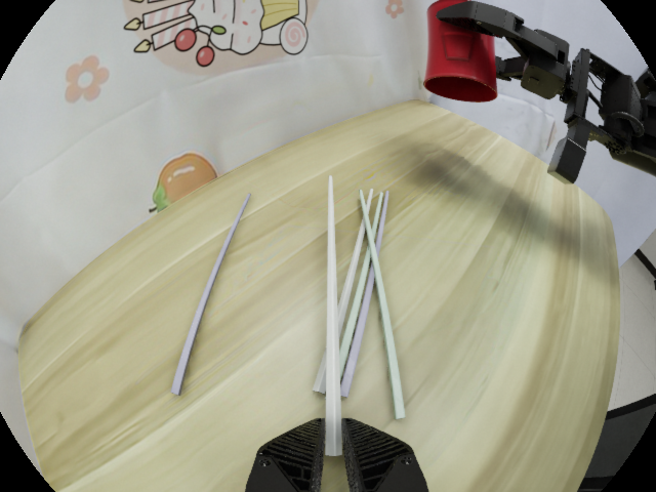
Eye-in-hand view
(1) The green chopstick at (x=376, y=269) is how far from the camera (centimetres)?
Solution: about 22.7 cm
(2) how about the point at (x=318, y=335), is it farther than 45 cm from the camera
Solution: no
(3) Find the depth of the lavender chopstick at (x=201, y=308). Report lengths in centimetres.
Solution: about 20.4 cm
(4) For this image, determine the depth of the point at (x=123, y=350). Report lengths in centimetres.
Solution: about 17.6 cm
